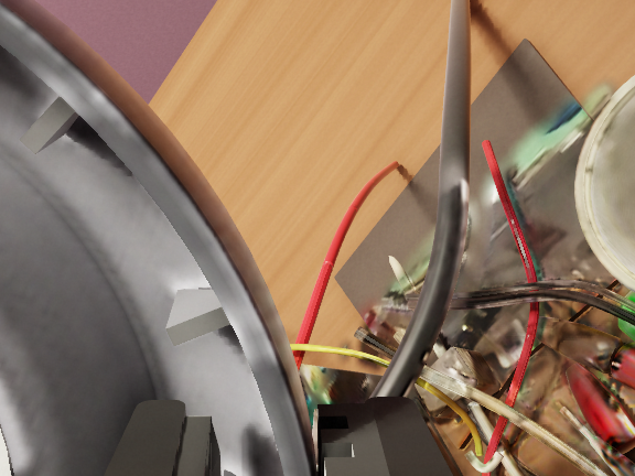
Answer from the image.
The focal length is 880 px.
Query: Approach-axis distance from fingertips to the red tapered cap at pixel (619, 421), please.
Result: Approx. 227mm.
Query: can u tell if the beige wire at pixel (507, 414) is left or right of gripper
Result: Confirmed: right.
Query: 130mm forward along the gripper axis — would that still leave it short of the red wire at pixel (497, 182)?
Result: yep
Query: Fingertips: closer than 400mm to the black wire at pixel (551, 296)?
Result: yep
